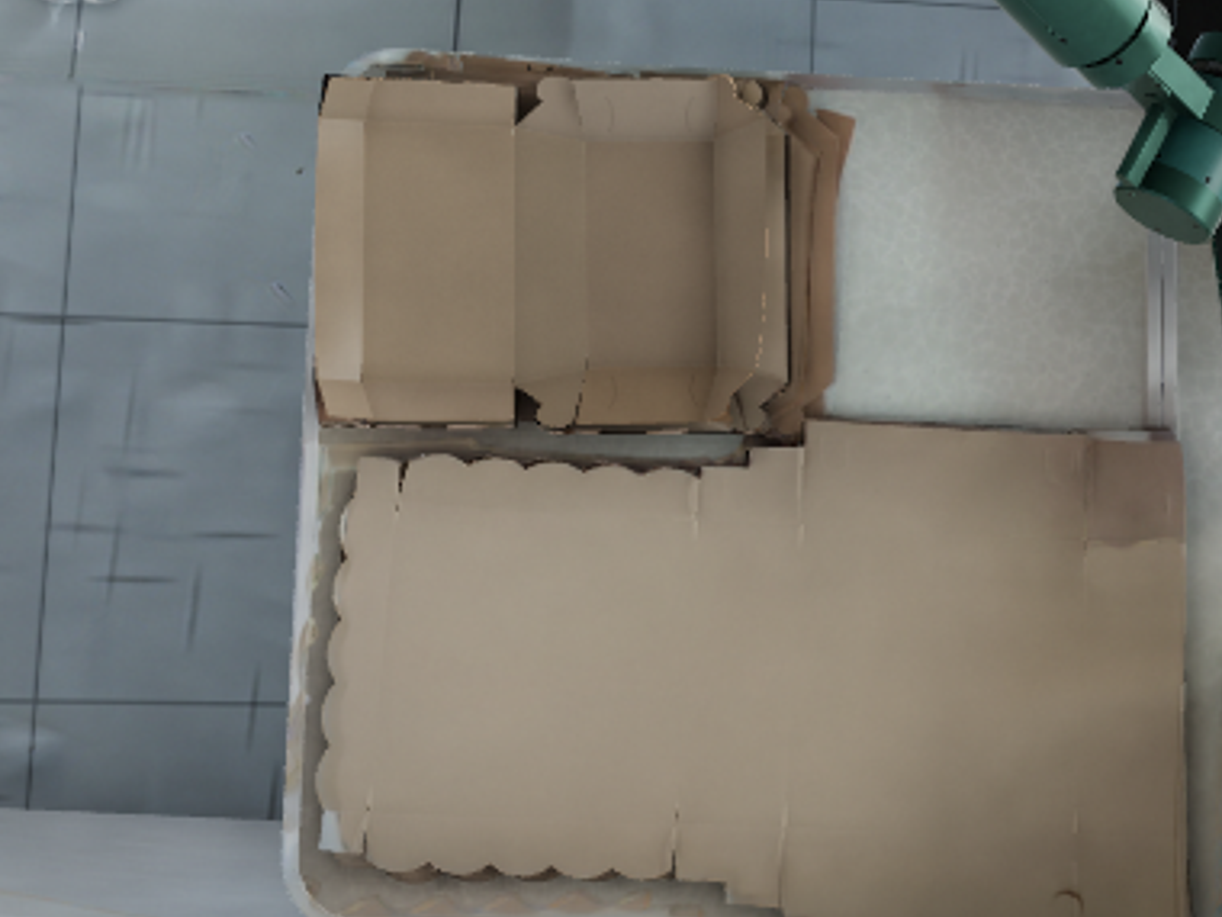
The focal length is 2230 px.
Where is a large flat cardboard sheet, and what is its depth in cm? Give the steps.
Location: (959, 696)
Opposite edges: (334, 677), (1182, 686)
Size in the image = sqrt((1182 - 334)^2 + (686 - 677)^2) = 848 px
True size ≈ 58.0 cm
Depth = focal length * true size / size in the image = 2230 * 58.0 / 848 = 152.5 cm
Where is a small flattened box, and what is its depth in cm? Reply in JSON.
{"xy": [824, 185], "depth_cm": 158.8}
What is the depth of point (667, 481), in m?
1.531
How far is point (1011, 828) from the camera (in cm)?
152.1
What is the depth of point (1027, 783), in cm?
152.9
